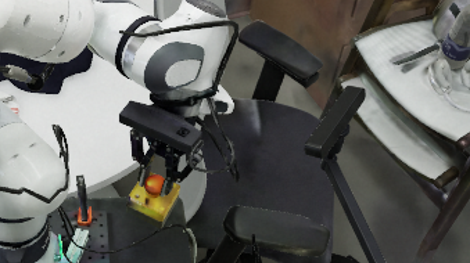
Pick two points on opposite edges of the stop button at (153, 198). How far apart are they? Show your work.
Real span: about 8.1 cm
Opposite edges: (133, 188), (173, 208)
Span in the image = sqrt((173 - 133)^2 + (208 - 188)^2) = 45 px
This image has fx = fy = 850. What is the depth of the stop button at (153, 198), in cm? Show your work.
Distance from the camera = focal length * real span / span in the image = 850 * 8.1 / 45 = 153.0 cm
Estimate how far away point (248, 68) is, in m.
3.118
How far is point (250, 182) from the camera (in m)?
2.204
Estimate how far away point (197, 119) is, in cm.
139.2
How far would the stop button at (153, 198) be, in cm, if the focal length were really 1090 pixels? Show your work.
Distance from the camera = focal length * real span / span in the image = 1090 * 8.1 / 45 = 196.2 cm
